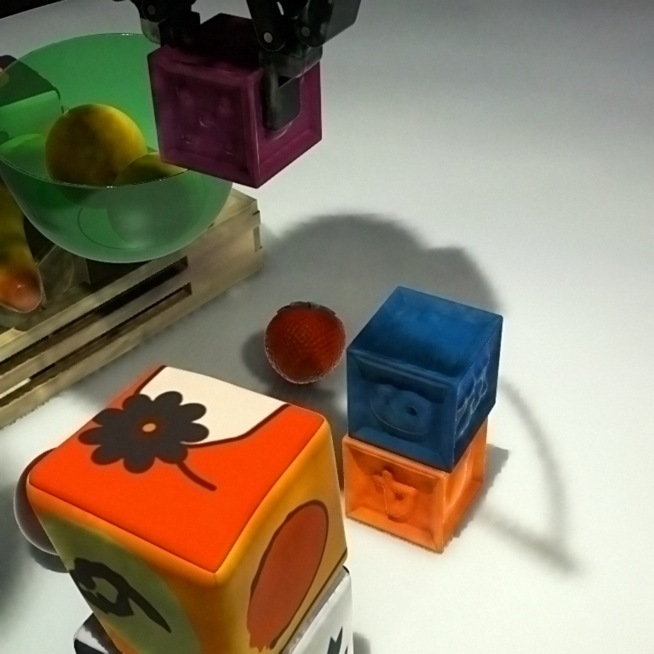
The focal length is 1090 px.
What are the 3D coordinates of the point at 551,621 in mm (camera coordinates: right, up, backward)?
(102, -134, -497)

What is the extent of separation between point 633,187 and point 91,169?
392 mm

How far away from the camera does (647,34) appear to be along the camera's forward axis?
99.8 centimetres

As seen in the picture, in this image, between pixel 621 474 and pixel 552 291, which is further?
pixel 552 291

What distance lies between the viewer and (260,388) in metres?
0.630

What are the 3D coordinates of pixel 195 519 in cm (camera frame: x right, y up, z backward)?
(-4.1, -6.0, -34.1)

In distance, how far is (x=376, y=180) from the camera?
2.653 feet

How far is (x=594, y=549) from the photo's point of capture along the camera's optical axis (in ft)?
1.736

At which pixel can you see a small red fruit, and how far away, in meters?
[296, 345], 0.605 meters

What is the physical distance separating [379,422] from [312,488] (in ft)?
0.446

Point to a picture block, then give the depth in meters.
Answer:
(252, 536), 0.343 meters

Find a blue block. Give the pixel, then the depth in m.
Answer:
(425,366), 0.480 m

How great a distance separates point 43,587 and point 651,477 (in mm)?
311

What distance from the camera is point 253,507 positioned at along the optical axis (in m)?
0.346

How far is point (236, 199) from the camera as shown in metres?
0.692

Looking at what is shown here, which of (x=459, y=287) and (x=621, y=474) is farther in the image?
(x=459, y=287)

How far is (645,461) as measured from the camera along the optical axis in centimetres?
57.4

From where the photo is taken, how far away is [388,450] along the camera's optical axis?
509mm

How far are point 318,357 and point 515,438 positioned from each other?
0.117 m

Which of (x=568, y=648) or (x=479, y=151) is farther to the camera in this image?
(x=479, y=151)

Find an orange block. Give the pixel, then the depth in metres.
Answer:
(396, 508), 0.529 metres
